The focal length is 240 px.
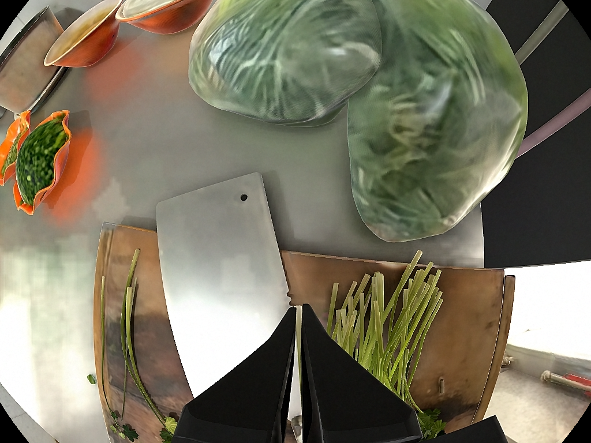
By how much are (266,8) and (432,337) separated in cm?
28.6

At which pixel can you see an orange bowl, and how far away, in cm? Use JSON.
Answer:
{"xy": [103, 38], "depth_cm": 22.1}

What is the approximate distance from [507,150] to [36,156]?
1.670 ft

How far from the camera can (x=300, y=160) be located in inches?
8.55

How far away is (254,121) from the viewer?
8.89 inches

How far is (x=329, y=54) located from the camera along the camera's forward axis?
0.12m

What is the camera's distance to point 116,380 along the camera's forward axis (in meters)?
0.15

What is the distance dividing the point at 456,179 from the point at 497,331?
16.5 cm

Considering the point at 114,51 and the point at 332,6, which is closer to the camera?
the point at 332,6

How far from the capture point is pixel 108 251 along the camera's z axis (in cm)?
17.3

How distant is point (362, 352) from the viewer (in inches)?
5.86

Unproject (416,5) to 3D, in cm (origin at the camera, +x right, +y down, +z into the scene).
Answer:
(7.9, -14.1, 9.5)

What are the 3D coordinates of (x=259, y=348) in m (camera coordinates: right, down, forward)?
(-0.011, 0.039, 0.065)

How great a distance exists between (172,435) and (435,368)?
24.6 cm

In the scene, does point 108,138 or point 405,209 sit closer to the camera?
point 405,209

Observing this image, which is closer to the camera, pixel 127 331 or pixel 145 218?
pixel 127 331

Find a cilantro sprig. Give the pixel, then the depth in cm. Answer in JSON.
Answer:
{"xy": [130, 289], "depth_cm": 15.9}

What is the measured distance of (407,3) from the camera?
0.10m

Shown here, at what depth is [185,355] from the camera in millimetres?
154
